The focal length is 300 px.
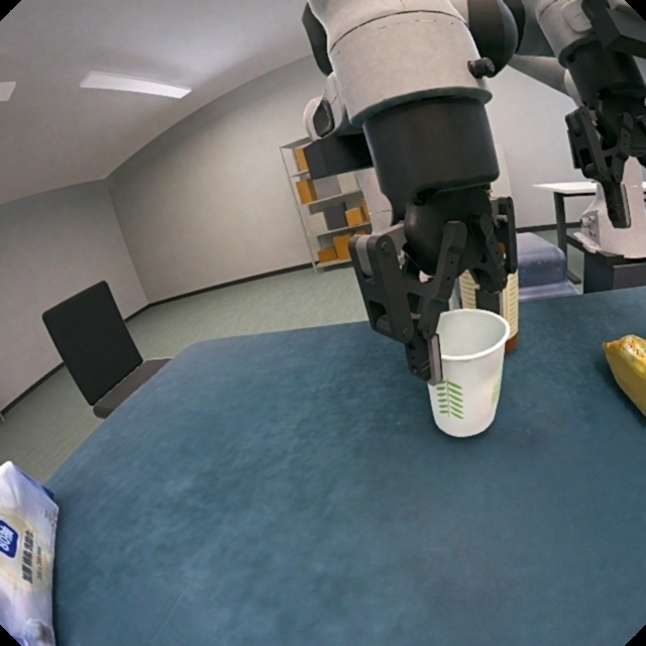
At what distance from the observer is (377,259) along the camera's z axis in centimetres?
13.9

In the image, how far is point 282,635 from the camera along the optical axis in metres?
0.112

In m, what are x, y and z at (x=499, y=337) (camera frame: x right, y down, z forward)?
(0.131, 0.011, 0.201)

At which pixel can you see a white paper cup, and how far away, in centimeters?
(476,374), 18.0 centimeters

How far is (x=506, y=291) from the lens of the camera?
26.1 cm

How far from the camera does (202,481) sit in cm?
25.3

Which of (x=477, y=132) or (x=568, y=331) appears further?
(x=568, y=331)

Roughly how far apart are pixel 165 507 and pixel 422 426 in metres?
0.255

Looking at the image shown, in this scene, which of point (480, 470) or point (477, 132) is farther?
point (480, 470)

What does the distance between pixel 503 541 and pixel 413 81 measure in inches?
10.18

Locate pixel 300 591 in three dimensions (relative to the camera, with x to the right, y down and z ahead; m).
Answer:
(-0.014, 0.172, 0.141)

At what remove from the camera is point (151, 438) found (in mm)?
336

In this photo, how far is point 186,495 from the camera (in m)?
0.239

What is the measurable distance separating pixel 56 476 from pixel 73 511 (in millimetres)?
114

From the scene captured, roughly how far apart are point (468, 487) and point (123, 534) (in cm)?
30.6

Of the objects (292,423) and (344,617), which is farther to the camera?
(292,423)

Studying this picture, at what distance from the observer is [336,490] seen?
21.5 centimetres

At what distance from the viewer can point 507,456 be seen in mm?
189
